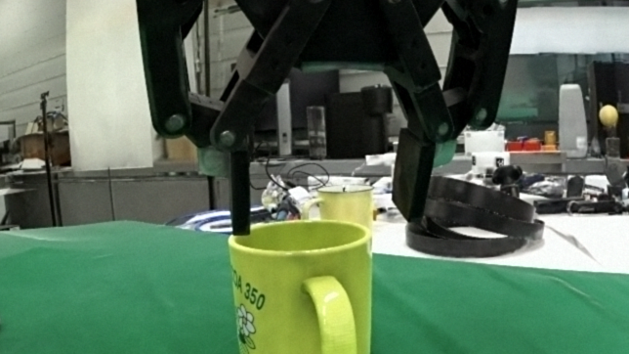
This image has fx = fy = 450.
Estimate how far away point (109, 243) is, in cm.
68.1
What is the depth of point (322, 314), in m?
0.197
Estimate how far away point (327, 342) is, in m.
0.193
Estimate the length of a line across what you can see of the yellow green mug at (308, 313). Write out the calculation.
Actual size: about 7.9 cm
Opposite edges: (235, 313), (371, 313)
Size in pixels = 371 - 235 = 136 px
